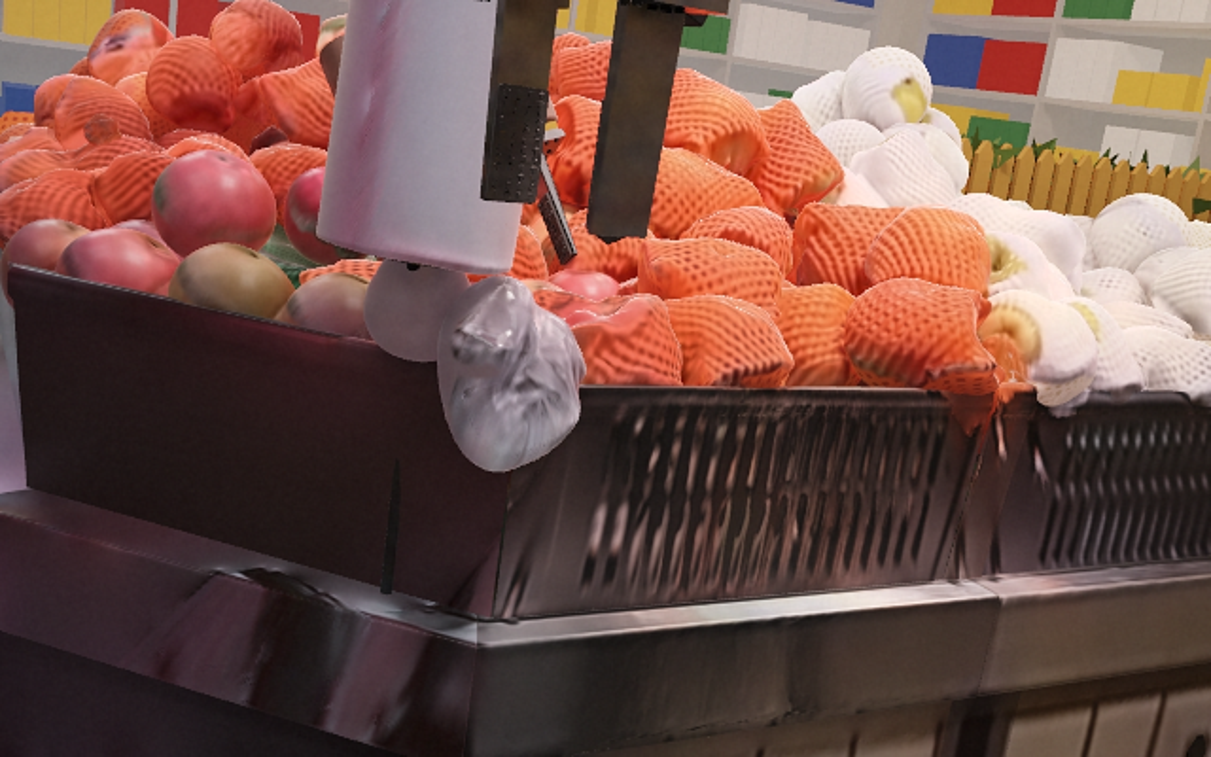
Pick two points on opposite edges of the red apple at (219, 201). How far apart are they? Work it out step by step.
Real size ≈ 8.2 cm
Endpoints: (151, 208), (274, 196)
Size in pixels = sqrt((274 - 151)^2 + (208 - 196)^2) = 124 px
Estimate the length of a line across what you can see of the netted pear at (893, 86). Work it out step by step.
Real size ≈ 9.1 cm
Endpoints: (842, 99), (929, 77)
Size in pixels = sqrt((929 - 842)^2 + (99 - 77)^2) = 90 px
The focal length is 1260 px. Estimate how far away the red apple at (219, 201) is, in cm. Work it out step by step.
Depth = focal length * real size / size in pixels = 1260 * 8.2 / 124 = 83.3 cm
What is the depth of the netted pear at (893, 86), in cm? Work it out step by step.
Depth = focal length * real size / size in pixels = 1260 * 9.1 / 90 = 127.4 cm
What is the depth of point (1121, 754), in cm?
109.6
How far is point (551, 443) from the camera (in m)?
0.729
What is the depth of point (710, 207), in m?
1.020
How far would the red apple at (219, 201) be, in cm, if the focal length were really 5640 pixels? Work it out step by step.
Depth = focal length * real size / size in pixels = 5640 * 8.2 / 124 = 373.0 cm
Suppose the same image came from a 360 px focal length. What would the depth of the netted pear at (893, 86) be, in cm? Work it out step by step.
Depth = focal length * real size / size in pixels = 360 * 9.1 / 90 = 36.4 cm
